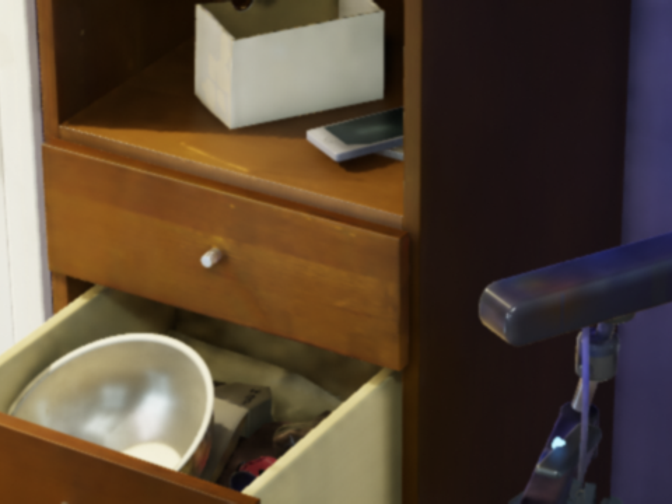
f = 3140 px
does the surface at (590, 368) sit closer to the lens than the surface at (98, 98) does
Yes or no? Yes.
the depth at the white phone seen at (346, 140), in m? 2.60 m.
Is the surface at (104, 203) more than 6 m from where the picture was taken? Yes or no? No.
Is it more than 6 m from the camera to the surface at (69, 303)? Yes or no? No.
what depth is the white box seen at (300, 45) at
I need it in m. 2.64 m.
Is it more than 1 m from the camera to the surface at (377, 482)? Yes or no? Yes.
